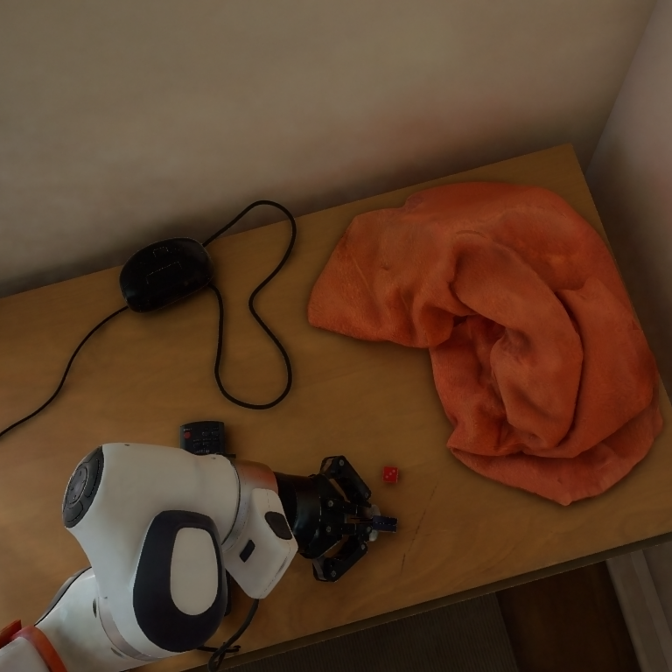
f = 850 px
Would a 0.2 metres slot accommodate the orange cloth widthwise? no
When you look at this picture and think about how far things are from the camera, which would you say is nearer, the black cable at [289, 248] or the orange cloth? orange cloth
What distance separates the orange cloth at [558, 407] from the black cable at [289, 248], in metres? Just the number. 0.372
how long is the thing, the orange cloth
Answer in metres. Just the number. 0.409
